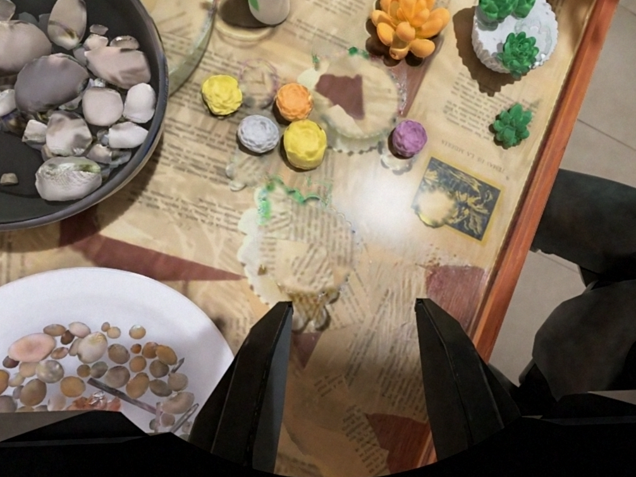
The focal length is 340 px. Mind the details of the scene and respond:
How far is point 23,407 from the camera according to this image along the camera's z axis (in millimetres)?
218

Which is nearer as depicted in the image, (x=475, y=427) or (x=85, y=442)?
(x=85, y=442)

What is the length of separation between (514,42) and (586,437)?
28.3 centimetres

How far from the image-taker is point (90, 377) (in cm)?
22.5

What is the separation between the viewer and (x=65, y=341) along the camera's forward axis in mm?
221

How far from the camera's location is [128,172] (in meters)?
0.181

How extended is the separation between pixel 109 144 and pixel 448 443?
0.713 ft

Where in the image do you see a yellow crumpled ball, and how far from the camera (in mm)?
[216,91], 231 mm

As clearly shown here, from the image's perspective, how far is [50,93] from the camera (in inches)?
7.63

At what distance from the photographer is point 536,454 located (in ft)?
0.044

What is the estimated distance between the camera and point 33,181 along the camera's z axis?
8.13 inches

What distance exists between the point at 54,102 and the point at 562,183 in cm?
44.1

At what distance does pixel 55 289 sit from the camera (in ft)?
0.702

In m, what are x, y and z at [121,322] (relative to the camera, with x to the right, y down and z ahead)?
(-0.118, 0.050, 0.226)

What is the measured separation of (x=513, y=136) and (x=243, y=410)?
0.859ft

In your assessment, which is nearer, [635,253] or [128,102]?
[128,102]

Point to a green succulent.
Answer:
(522, 50)

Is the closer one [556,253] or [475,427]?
[475,427]

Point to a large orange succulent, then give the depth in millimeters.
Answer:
(418, 19), 228 millimeters

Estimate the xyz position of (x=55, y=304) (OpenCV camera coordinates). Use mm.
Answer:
(-149, 38, 218)
